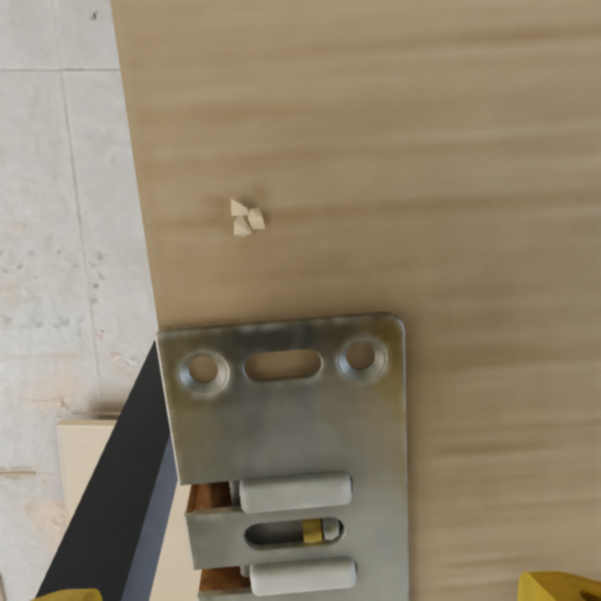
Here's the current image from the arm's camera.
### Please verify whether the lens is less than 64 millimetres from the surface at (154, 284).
No.

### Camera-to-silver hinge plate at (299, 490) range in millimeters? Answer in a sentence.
Relative to the camera, the silver hinge plate at (299, 490) sits at a depth of 96 millimetres.

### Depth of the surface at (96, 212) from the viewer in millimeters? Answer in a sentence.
The surface at (96, 212) sits 841 millimetres from the camera.

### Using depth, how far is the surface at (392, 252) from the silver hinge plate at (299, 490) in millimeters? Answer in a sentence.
Going straight from the surface at (392, 252) to the silver hinge plate at (299, 490) covers 40 millimetres.

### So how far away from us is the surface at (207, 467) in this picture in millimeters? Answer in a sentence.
In this image, the depth of the surface at (207, 467) is roughly 96 millimetres.

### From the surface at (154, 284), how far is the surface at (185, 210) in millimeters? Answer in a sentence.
The surface at (185, 210) lies at a distance from the surface at (154, 284) of about 12 millimetres.

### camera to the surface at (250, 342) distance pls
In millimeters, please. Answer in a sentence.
The surface at (250, 342) appears at a camera distance of 89 millimetres.

